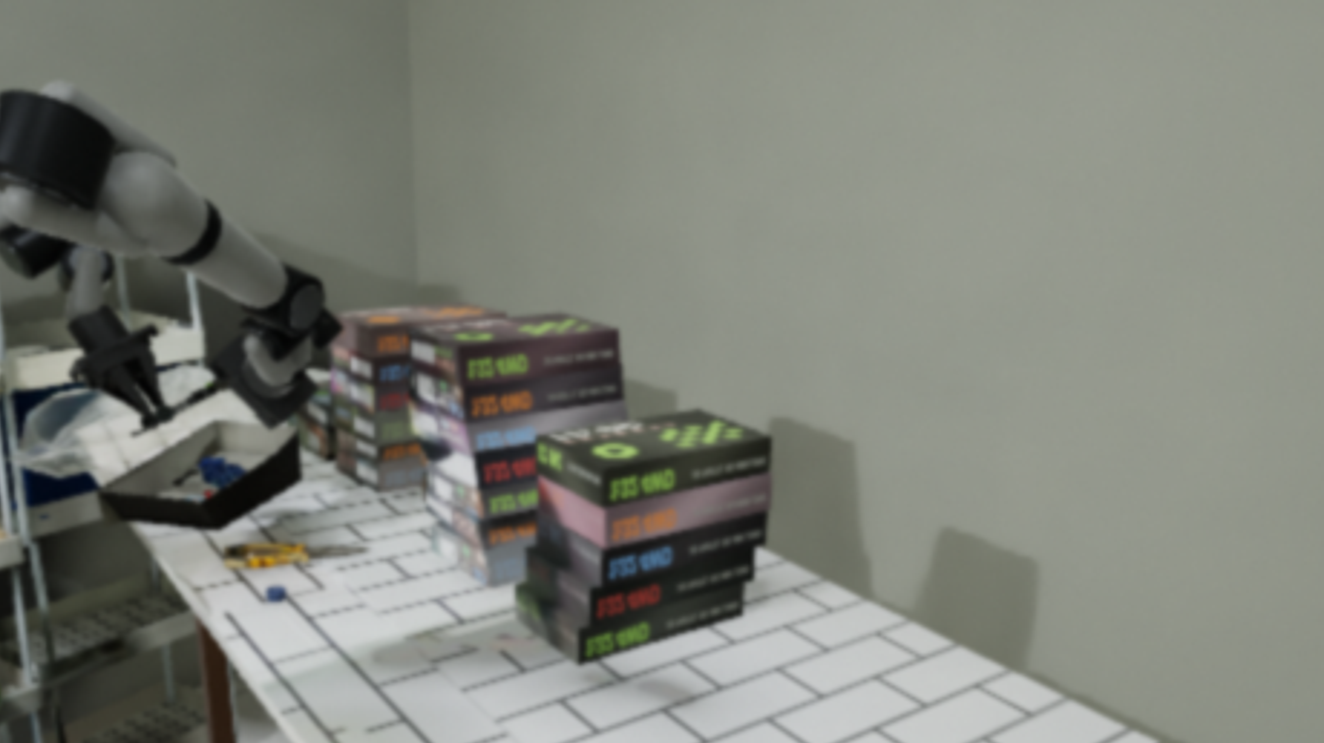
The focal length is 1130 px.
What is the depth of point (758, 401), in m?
1.90
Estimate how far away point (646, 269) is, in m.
2.02
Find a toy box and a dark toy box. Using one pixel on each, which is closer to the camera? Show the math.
Toy box: pixel (467, 361), depth ≈ 123.0 cm
Dark toy box: pixel (637, 467), depth ≈ 108.0 cm
Compare the depths: 108.0 < 123.0
Answer: dark toy box
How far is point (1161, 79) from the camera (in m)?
1.36
